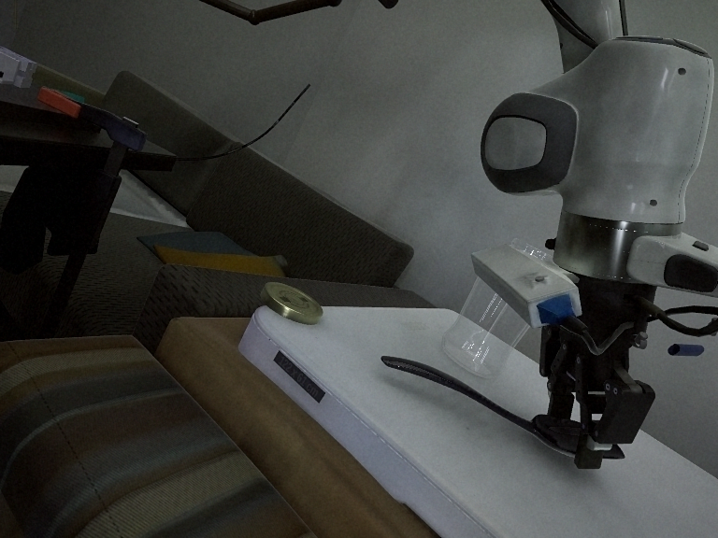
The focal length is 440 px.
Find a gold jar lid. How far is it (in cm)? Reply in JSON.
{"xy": [276, 300], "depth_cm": 42.1}
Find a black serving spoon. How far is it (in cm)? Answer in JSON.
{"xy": [557, 434], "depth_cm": 43.8}
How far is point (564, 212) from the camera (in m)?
0.37
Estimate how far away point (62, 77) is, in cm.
156.4
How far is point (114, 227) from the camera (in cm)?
104.9
